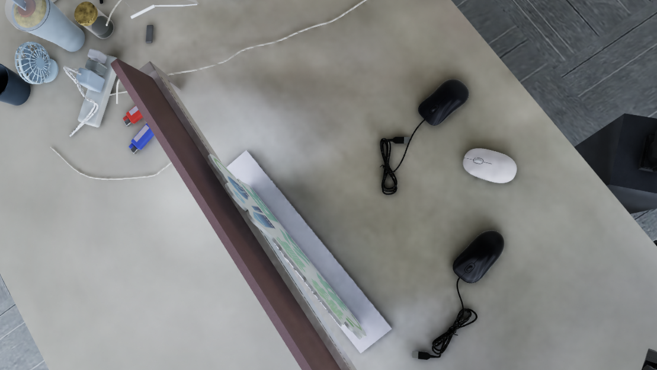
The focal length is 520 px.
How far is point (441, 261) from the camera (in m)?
1.043
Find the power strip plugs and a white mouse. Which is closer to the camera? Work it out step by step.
Power strip plugs: at (94, 77), depth ≈ 118.7 cm
White mouse: at (481, 159), depth ≈ 101.9 cm
Comparison: 101.9 < 118.7
Answer: white mouse
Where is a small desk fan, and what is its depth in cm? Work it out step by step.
Position in the image: (41, 68)
Edge pixels: (19, 46), (49, 82)
Apparent span = √((49 - 19)² + (82 - 46)²) = 47 px
Real span ≈ 10.6 cm
Distance from the camera = focal length · real span / apparent span = 520 · 10.6 / 47 = 117.3 cm
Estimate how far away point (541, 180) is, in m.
1.016
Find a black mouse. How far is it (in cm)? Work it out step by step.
Position in the image: (428, 109)
Edge pixels: (425, 119), (463, 83)
Apparent span = √((463 - 425)² + (119 - 83)²) = 52 px
Real span ≈ 10.2 cm
Distance from the camera = focal length · real span / apparent span = 520 · 10.2 / 52 = 102.0 cm
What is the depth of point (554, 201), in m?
1.007
